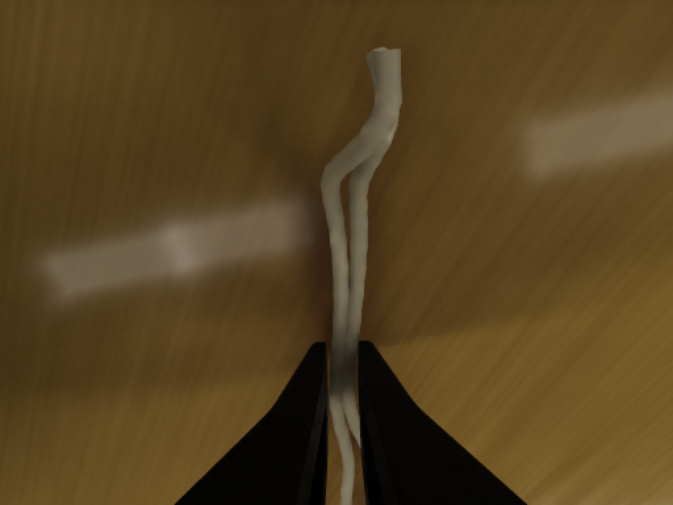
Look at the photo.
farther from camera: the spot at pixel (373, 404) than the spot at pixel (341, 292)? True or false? false
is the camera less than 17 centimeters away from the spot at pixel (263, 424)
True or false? true
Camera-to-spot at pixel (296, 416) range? 7.6 centimeters
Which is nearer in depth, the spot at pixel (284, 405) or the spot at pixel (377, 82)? the spot at pixel (377, 82)
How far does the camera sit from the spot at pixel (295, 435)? 7.0 centimeters
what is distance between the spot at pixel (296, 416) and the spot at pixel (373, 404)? 1.3 centimeters
